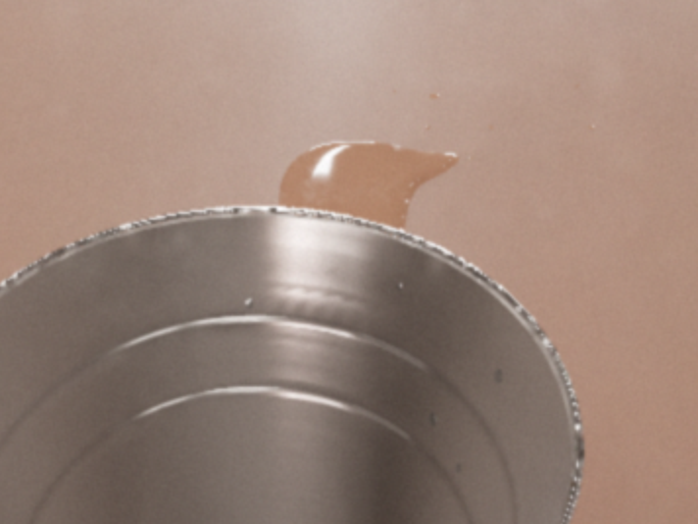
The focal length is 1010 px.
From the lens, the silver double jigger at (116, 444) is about 9.1 cm away.
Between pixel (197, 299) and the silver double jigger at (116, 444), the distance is 1.5 cm.
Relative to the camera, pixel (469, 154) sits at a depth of 44.7 cm.
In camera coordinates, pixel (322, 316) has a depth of 9.2 cm.
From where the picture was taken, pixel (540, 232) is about 40.3 cm away.
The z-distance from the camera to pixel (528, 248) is 39.4 cm.
